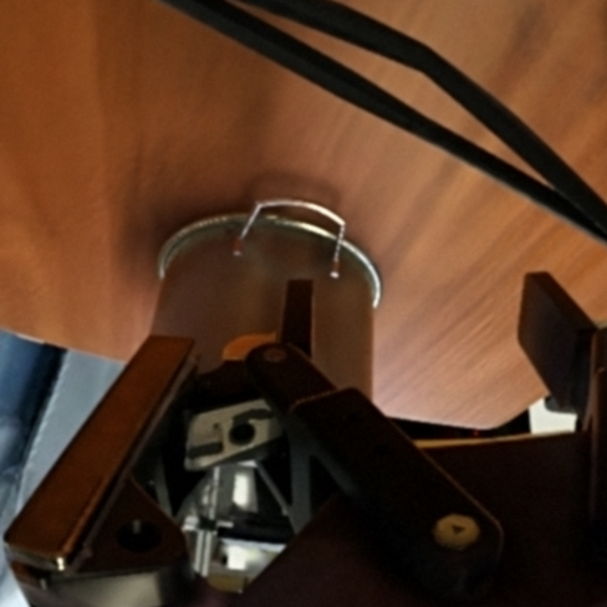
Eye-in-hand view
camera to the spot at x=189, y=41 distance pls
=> approx. 16.6 cm
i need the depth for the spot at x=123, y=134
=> approx. 20.0 cm
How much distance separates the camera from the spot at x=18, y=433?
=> approx. 61.5 cm
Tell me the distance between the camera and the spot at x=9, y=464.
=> approx. 60.9 cm
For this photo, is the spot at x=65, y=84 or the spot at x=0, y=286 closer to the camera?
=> the spot at x=65, y=84
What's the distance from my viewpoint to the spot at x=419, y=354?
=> approx. 31.7 cm
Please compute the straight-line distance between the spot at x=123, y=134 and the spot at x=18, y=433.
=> approx. 52.0 cm
